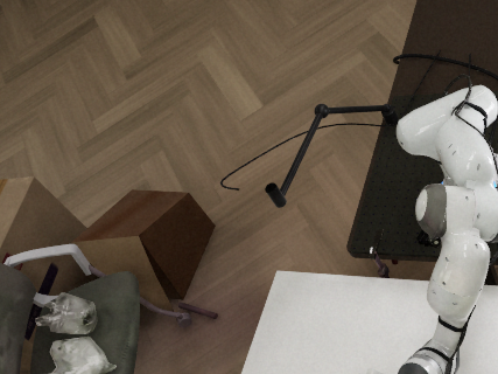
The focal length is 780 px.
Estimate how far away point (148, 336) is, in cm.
340.9
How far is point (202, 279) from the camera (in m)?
3.487
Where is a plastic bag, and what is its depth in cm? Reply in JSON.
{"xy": [85, 357], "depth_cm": 285.7}
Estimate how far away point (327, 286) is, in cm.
232.3
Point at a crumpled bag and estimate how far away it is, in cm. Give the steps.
Pixel: (81, 314)
Edges: (51, 309), (96, 324)
Size in pixels = √((96 − 51)² + (324 − 309)²) = 47 px
Actual size ≈ 17.1 cm
Distance from the camera = focal length × actual size / size in pixels = 780 × 17.1 / 47 = 283.8 cm
